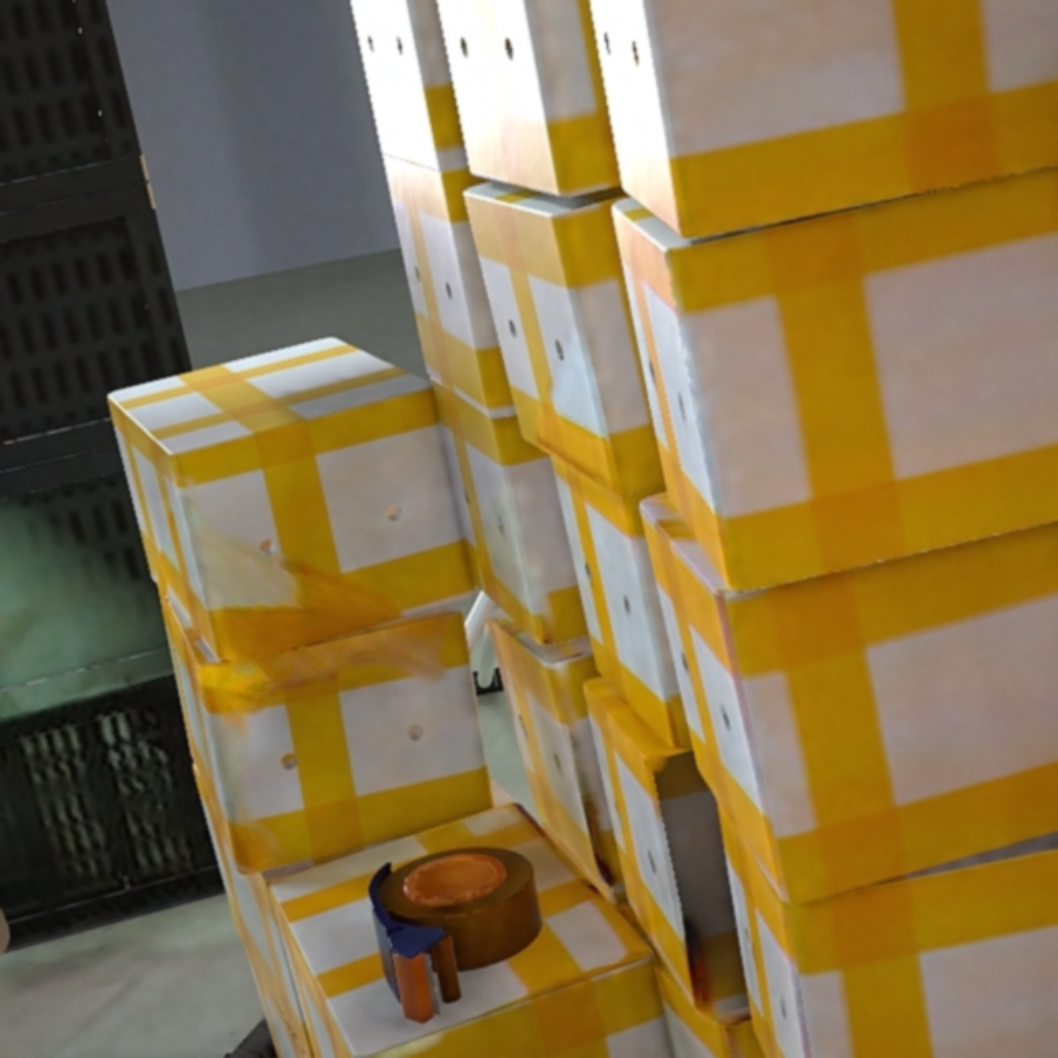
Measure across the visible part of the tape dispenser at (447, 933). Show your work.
Actual size ≈ 12.0 cm
Edge pixels: (378, 948), (540, 915)
Apparent size = √((540 - 378)² + (948 - 915)²) = 165 px
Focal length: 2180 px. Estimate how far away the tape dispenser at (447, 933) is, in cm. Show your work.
Distance = focal length × actual size / apparent size = 2180 × 12.0 / 165 = 158.5 cm
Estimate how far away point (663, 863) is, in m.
1.39
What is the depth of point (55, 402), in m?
2.46
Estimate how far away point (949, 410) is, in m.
1.08
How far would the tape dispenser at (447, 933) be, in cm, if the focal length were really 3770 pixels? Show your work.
Distance = focal length × actual size / apparent size = 3770 × 12.0 / 165 = 274.2 cm
